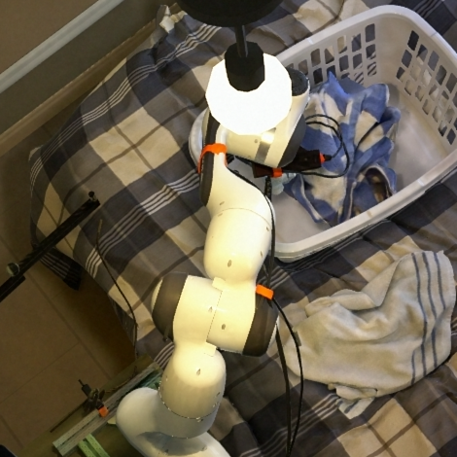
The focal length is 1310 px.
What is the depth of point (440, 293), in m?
2.834
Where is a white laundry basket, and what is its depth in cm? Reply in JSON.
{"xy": [395, 23], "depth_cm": 287.6}
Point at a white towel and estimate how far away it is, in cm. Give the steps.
Location: (377, 336)
Edge pixels: (361, 289), (410, 385)
Size in pixels = sqrt((410 - 361)^2 + (385 - 289)^2) = 108 px
Actual size: about 23.4 cm
Distance from the camera = focal length * actual size / size in pixels = 1310 * 23.4 / 108 = 283.8 cm
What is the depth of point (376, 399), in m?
2.786
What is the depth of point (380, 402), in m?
2.785
